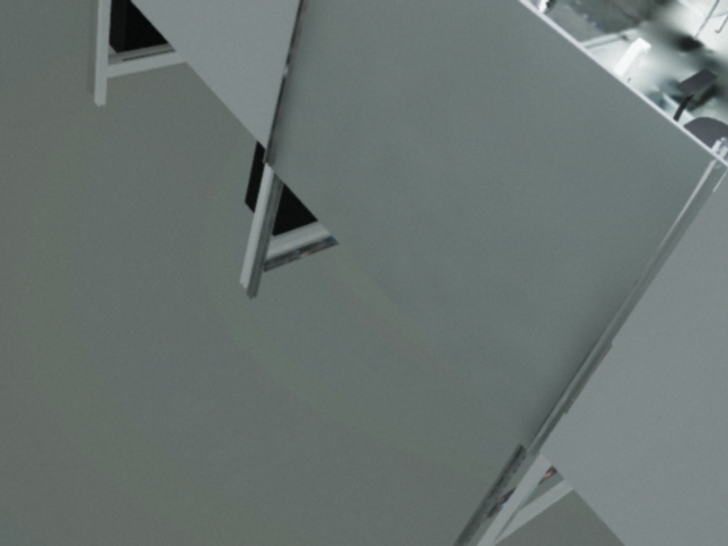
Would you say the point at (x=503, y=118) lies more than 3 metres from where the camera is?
no
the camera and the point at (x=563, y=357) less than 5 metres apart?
yes
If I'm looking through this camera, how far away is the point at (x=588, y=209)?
about 2.08 metres
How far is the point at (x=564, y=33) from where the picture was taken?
about 1.99 metres
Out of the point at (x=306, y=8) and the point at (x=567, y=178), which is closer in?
the point at (x=567, y=178)
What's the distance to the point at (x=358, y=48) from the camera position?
about 2.52 metres
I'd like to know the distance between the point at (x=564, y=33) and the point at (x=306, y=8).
about 0.92 metres
